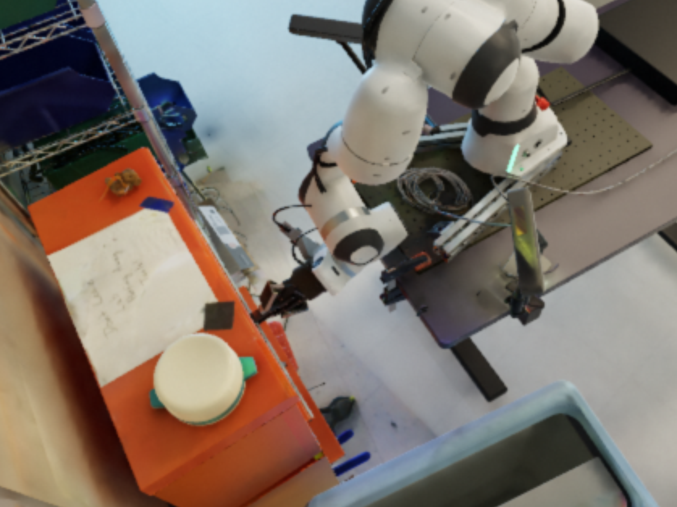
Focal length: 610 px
Operator: What's the z-distance of the round tub at [188, 383] from the camera?
Robot: About 85.2 centimeters.
Operator: How far back from the lens is the black bar clamp at [391, 272]?
Robot: About 120.4 centimeters.
Operator: Using depth, how far is the black bar clamp at [391, 272] from the round tub at [188, 383]?
Robot: About 49.6 centimeters.
Operator: Which sits further from the lens, point [44, 265] or the white rectangular sheet at [120, 293]?
Robot: Point [44, 265].
Operator: Find how much deeper point [555, 283] is than point [20, 341] in this image.
Robot: About 26.8 centimeters.
Operator: Give me the range from the camera to point [100, 63].
Robot: About 125.8 centimeters.
